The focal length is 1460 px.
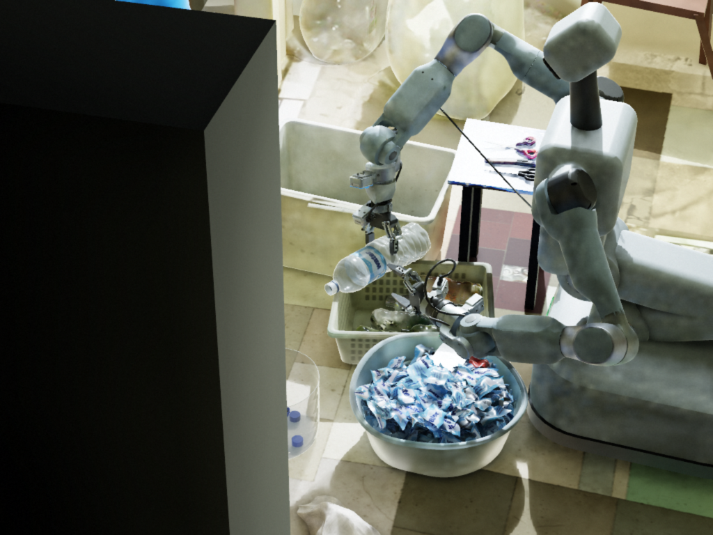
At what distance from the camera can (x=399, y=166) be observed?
363.9 cm

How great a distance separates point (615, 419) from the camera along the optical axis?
348.8 cm

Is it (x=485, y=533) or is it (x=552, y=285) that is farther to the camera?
(x=552, y=285)

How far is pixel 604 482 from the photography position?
11.694 feet

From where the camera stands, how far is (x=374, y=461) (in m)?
3.616

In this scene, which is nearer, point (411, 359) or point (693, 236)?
point (411, 359)

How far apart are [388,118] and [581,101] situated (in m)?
0.511

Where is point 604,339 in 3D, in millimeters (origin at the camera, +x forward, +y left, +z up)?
(3129, -532, -155)

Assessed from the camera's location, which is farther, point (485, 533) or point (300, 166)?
point (300, 166)

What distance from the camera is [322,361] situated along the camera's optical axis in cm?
391.8

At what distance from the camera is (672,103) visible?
5026mm

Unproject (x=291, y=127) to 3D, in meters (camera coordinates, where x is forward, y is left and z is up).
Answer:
(4.330, 0.193, 0.417)

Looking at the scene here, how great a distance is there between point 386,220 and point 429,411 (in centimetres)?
49.8

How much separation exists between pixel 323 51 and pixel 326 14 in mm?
133

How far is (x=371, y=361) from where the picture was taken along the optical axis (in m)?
3.707

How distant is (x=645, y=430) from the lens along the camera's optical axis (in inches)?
136.92

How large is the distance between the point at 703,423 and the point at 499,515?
1.730 ft
